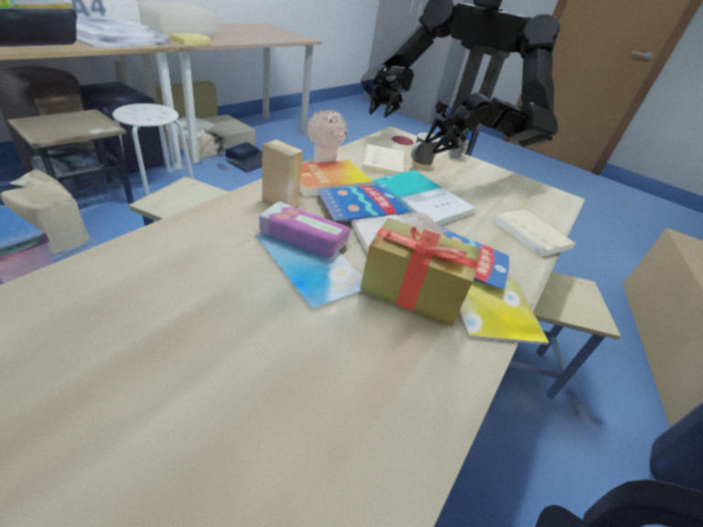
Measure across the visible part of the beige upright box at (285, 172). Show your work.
Real size ≈ 10.3 cm
Opposite edges: (261, 171), (300, 174)
Size in the image = √((300 − 261)² + (174 − 171)²) = 39 px
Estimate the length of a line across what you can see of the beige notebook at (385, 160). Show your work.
Real size ≈ 13.7 cm
Opposite edges: (365, 156), (403, 164)
Size in the image = √((403 − 365)² + (164 − 156)²) = 39 px
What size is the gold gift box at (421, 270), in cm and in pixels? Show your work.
Real size ≈ 20.5 cm
Opposite edges: (368, 252), (469, 288)
Size in the image = √((469 − 368)² + (288 − 252)²) = 107 px
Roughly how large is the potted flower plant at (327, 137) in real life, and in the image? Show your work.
Real size ≈ 15.4 cm
Opposite edges: (325, 109), (330, 160)
Size in the image = √((330 − 325)² + (160 − 109)²) = 51 px
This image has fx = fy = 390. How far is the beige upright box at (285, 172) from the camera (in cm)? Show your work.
Distance = focal length × real size / size in the image = 390 × 10.3 / 39 = 103.0 cm
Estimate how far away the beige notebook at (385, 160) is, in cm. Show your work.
Distance = focal length × real size / size in the image = 390 × 13.7 / 39 = 137.0 cm
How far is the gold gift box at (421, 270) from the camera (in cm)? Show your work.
Distance = focal length × real size / size in the image = 390 × 20.5 / 107 = 74.7 cm
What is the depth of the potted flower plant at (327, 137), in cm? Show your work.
Distance = focal length × real size / size in the image = 390 × 15.4 / 51 = 117.8 cm
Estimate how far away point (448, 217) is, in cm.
110.0
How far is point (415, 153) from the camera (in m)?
1.380
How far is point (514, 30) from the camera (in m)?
1.405
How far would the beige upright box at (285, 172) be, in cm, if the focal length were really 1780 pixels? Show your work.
Distance = focal length × real size / size in the image = 1780 × 10.3 / 39 = 470.1 cm
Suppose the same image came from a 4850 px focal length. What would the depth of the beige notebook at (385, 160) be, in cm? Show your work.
Distance = focal length × real size / size in the image = 4850 × 13.7 / 39 = 1703.7 cm
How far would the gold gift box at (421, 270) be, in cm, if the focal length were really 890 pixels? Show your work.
Distance = focal length × real size / size in the image = 890 × 20.5 / 107 = 170.5 cm
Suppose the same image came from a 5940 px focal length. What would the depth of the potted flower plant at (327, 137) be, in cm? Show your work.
Distance = focal length × real size / size in the image = 5940 × 15.4 / 51 = 1793.6 cm
